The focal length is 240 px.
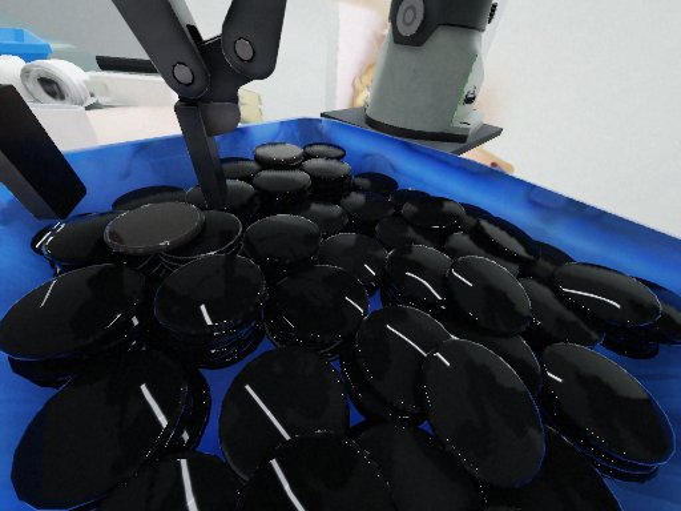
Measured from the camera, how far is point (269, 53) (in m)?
0.069

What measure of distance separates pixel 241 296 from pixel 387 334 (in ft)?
0.174

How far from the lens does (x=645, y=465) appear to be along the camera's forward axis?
69 millimetres

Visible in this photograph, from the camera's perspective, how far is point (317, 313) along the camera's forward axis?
0.088 metres

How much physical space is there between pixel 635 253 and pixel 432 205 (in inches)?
4.04

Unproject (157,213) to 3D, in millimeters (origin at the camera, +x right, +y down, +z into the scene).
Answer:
(-83, -19, 110)

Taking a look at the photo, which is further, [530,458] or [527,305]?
[527,305]

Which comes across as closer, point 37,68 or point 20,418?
point 20,418

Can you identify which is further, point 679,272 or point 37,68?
point 37,68

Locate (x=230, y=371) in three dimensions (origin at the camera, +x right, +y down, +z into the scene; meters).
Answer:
(-0.043, 0.046, 0.095)

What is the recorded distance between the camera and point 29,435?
6.1 centimetres

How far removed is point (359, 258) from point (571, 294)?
0.096 meters

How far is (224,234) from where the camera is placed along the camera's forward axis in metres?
0.109

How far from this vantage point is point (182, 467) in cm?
5.9

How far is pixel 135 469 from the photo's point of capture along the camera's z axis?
0.058m

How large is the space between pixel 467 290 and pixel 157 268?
0.136m

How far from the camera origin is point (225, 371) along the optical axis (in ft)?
0.312
